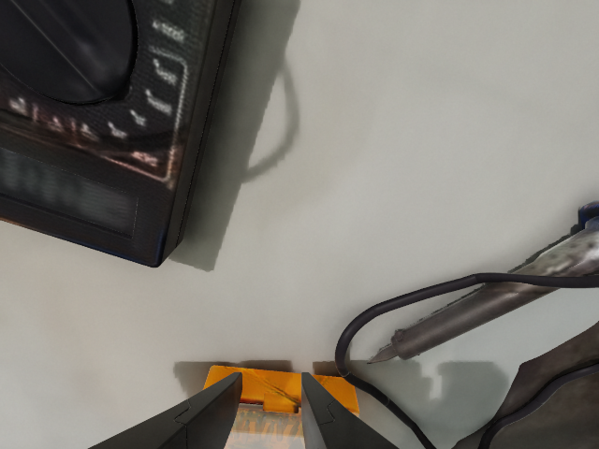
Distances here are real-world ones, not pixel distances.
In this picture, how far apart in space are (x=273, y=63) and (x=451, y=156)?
72 mm

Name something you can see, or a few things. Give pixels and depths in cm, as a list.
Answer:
- black power cord (341, 354): 11.9 cm
- soldering iron (472, 306): 10.7 cm

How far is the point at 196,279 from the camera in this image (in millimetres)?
115

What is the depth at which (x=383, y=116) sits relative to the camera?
0.085 metres

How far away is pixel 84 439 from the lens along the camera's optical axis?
177 mm

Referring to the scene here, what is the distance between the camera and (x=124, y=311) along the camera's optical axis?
0.405ft

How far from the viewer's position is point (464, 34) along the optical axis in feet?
0.245

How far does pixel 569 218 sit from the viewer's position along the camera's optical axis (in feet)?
0.334

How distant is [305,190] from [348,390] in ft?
0.396

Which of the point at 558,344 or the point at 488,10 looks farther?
the point at 558,344

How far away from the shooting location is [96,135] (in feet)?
0.219

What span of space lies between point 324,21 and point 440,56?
39 mm

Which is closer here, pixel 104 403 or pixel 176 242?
pixel 176 242

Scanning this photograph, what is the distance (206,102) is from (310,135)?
0.036 m

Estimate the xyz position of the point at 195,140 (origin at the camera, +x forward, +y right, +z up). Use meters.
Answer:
(0.074, -0.032, 0.026)

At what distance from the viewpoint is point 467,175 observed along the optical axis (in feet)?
0.308

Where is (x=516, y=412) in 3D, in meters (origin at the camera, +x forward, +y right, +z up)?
(0.161, 0.145, -0.126)

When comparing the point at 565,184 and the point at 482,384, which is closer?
the point at 565,184
